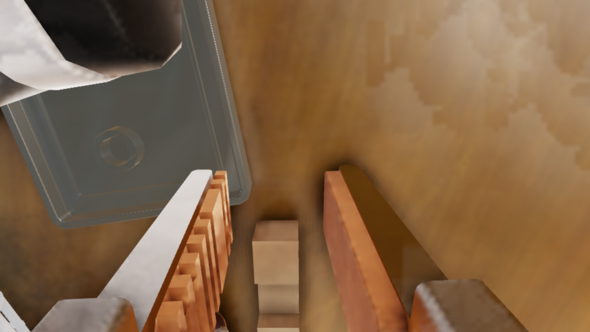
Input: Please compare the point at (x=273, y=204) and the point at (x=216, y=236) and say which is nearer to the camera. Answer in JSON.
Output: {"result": "point at (x=216, y=236)"}
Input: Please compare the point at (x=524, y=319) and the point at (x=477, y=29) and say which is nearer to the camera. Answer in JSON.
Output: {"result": "point at (x=477, y=29)"}
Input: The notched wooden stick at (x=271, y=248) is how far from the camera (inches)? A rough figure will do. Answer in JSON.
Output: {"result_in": 3}
